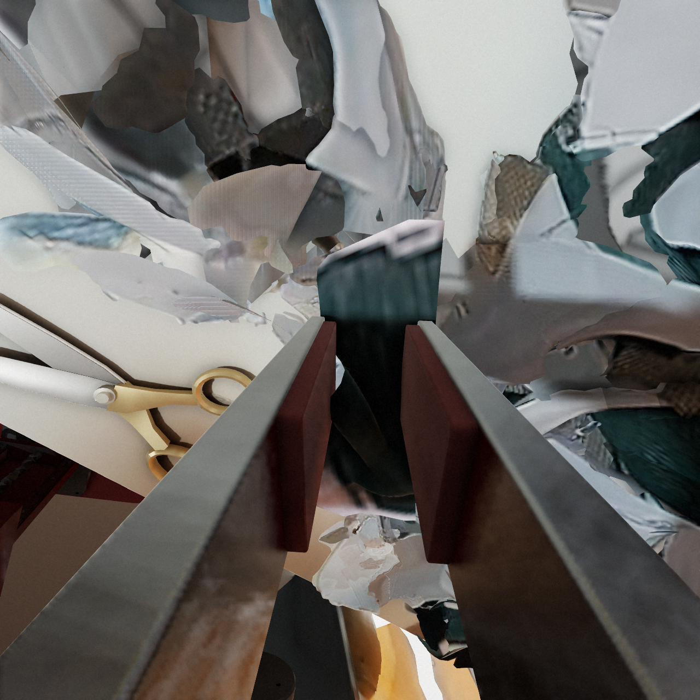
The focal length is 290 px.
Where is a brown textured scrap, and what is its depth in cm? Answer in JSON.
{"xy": [506, 182], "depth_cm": 21.4}
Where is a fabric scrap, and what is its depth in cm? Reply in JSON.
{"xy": [576, 401], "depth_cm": 21.3}
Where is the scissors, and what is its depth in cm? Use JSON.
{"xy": [110, 391], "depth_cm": 18.5}
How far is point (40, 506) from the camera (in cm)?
54.7
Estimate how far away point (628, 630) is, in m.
0.015
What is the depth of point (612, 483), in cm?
21.1
